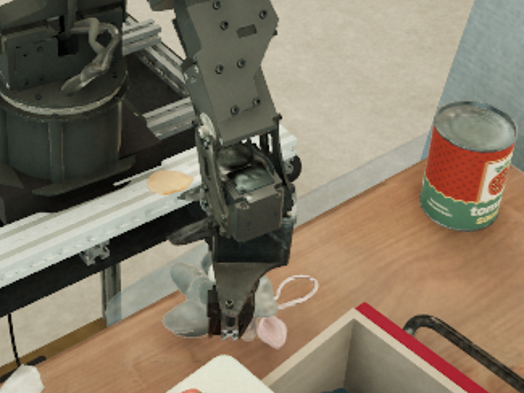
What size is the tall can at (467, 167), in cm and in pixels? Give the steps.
Real size: about 10.2 cm
Opposite edges: (455, 230), (480, 101)
Size in pixels = sqrt((480 - 455)^2 + (230 - 101)^2) = 131 px
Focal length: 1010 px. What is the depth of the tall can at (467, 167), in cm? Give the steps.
Depth = focal length * real size / size in pixels = 1010 * 10.2 / 131 = 78.6 cm
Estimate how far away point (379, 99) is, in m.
2.076
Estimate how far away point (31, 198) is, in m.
0.754
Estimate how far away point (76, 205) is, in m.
0.774
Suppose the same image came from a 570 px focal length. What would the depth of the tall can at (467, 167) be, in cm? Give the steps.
Depth = focal length * real size / size in pixels = 570 * 10.2 / 131 = 44.4 cm
